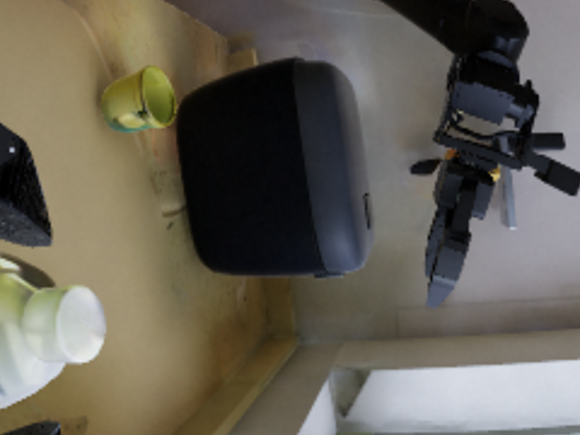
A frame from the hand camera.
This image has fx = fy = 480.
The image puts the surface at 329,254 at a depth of 56.7 cm.
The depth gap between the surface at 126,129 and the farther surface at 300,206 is 7.8 cm.
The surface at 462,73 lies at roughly 47.5 cm from the camera.
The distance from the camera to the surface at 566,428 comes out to 60.0 cm.
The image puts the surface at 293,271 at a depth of 59.4 cm.
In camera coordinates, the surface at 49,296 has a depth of 19.1 cm.
